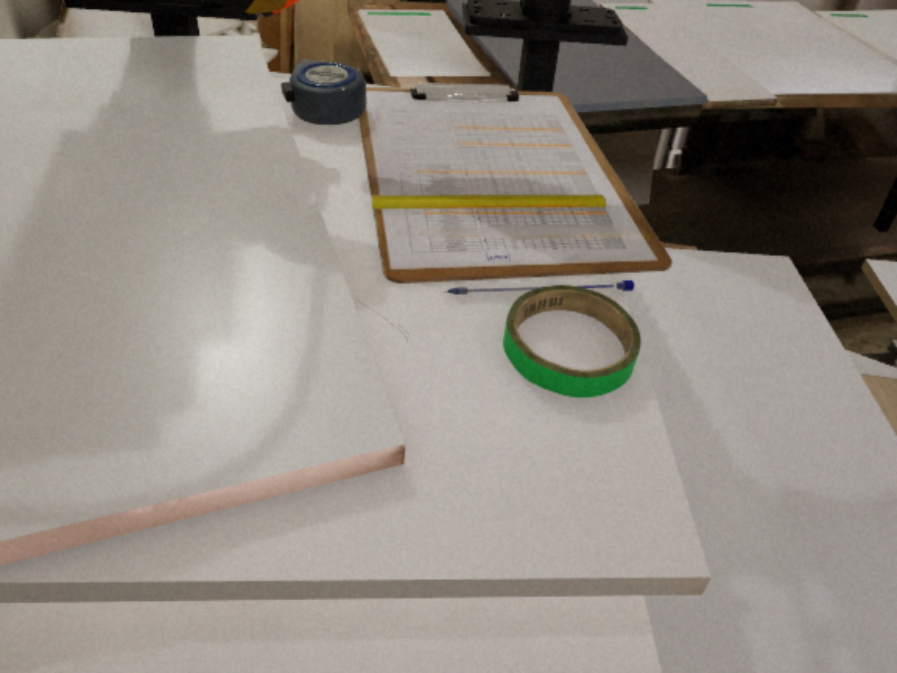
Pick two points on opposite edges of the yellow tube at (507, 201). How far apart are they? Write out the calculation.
True size: about 19.9 cm
Edge pixels: (372, 201), (605, 201)
Apparent size = 605 - 372 = 233 px
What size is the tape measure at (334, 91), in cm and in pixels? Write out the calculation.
True size: about 7.5 cm
Edge pixels: (282, 91), (365, 91)
Apparent size = 365 - 282 = 83 px
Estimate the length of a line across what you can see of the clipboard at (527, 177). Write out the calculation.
True size: about 22.9 cm
Edge pixels: (369, 185), (616, 173)
Apparent size = sqrt((616 - 369)^2 + (185 - 173)^2) = 247 px
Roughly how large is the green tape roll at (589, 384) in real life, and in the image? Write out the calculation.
True size: about 8.8 cm
Edge pixels: (506, 318), (635, 361)
Apparent size = sqrt((635 - 506)^2 + (361 - 318)^2) = 136 px
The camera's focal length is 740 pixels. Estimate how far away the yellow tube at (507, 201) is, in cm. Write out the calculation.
Depth = focal length * true size / apparent size = 740 * 19.9 / 233 = 63.2 cm
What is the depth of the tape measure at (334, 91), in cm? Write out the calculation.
Depth = focal length * true size / apparent size = 740 * 7.5 / 83 = 66.9 cm
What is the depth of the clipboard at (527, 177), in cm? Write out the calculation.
Depth = focal length * true size / apparent size = 740 * 22.9 / 247 = 68.6 cm
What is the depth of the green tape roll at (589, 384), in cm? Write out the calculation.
Depth = focal length * true size / apparent size = 740 * 8.8 / 136 = 47.9 cm
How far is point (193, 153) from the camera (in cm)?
59.4
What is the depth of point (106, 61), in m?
0.70
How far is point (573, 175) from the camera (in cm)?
68.0
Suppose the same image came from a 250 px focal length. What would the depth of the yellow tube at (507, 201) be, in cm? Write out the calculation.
Depth = focal length * true size / apparent size = 250 * 19.9 / 233 = 21.4 cm
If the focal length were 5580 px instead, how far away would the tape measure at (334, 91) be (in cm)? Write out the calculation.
Depth = focal length * true size / apparent size = 5580 * 7.5 / 83 = 504.2 cm
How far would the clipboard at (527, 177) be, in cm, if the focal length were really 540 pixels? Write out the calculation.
Depth = focal length * true size / apparent size = 540 * 22.9 / 247 = 50.1 cm
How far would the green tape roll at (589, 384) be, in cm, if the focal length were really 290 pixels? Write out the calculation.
Depth = focal length * true size / apparent size = 290 * 8.8 / 136 = 18.8 cm
